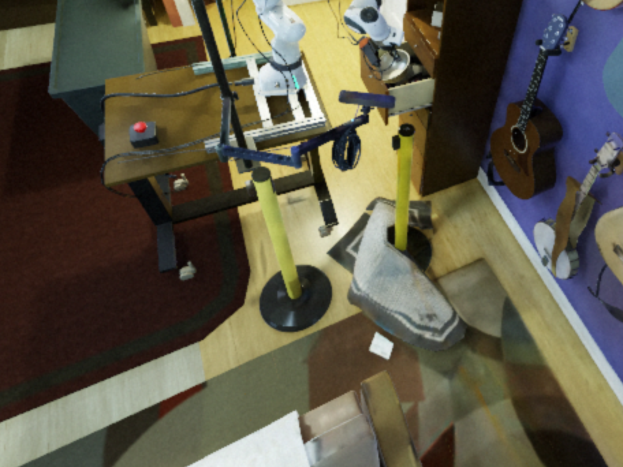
- Roughly how far is the barrier post near (306, 287) from the point at (519, 423) in the actual scene (feet)? No need to be exact.
= 4
- Can you tell how far the barrier post near (306, 287) is from the camera (feet)? No need to be exact.
= 9
- farther from camera: the point at (84, 264) than the point at (519, 423)? Reply YES or NO.
= YES
- Q: distance between the point at (503, 70) and the point at (279, 344) (feet)? No need to be exact.
= 6
- Who's farther from the camera here, the point at (503, 70) or the point at (279, 344)?
= point at (279, 344)
